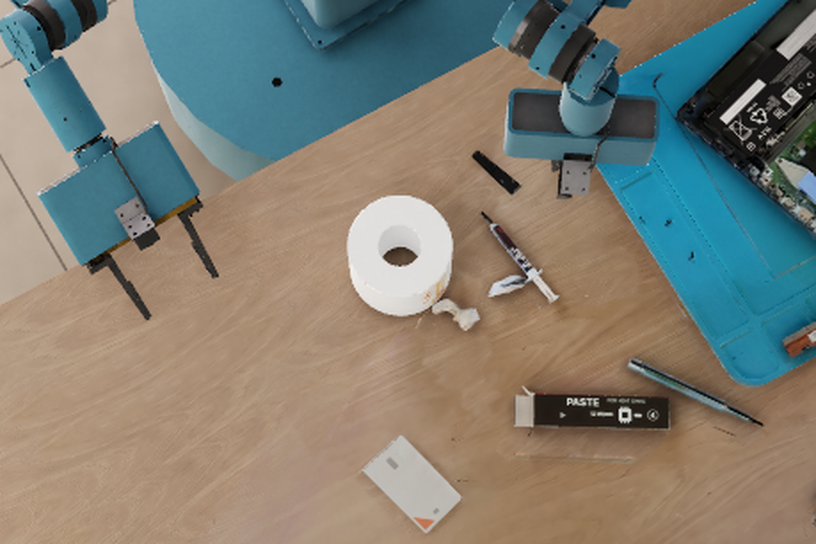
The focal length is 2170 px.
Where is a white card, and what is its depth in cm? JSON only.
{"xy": [411, 479], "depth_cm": 218.8}
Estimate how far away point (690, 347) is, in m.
2.192
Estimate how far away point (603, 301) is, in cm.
221.6
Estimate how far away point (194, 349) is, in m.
2.255
